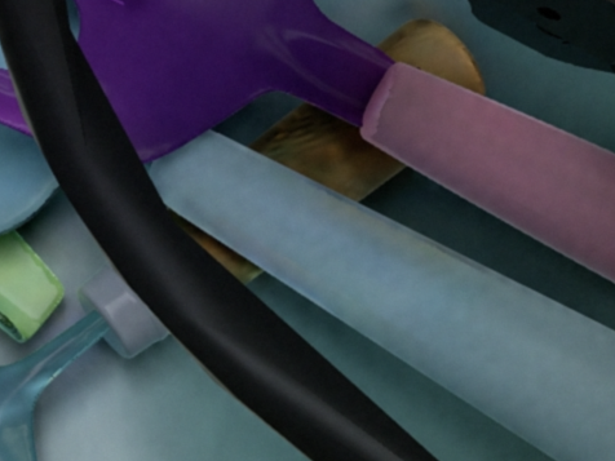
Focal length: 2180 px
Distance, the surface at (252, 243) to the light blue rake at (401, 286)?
2.9 centimeters
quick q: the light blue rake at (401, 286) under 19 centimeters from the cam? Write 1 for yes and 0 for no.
0
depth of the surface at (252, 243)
38.6 centimeters
